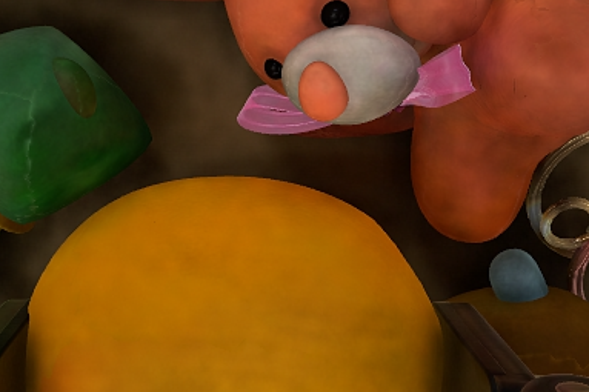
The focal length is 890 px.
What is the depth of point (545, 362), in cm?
14.8
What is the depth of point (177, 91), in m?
0.157
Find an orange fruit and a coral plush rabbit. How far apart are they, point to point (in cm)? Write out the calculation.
Orange fruit: at (157, 311), depth ≈ 11.6 cm
Coral plush rabbit: at (506, 96), depth ≈ 11.3 cm
Gap in the image plane ≈ 5.3 cm
Depth gap = 11.6 − 11.3 = 0.3 cm
Total distance = √(gap in the image plane² + depth gap²) = √(5.3² + 0.3²) = 5.3 cm
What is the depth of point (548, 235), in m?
0.163
